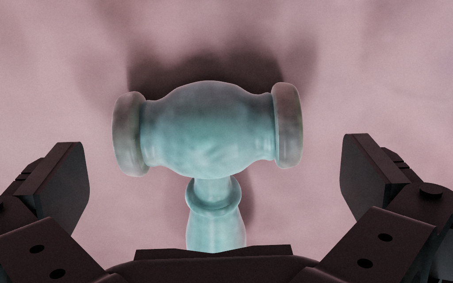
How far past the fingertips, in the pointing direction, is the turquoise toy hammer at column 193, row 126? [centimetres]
0.5
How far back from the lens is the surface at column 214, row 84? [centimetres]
16.2
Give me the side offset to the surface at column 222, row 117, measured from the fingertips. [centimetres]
right 0.3
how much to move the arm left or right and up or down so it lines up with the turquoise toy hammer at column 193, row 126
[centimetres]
left 0.7 and up 0.9
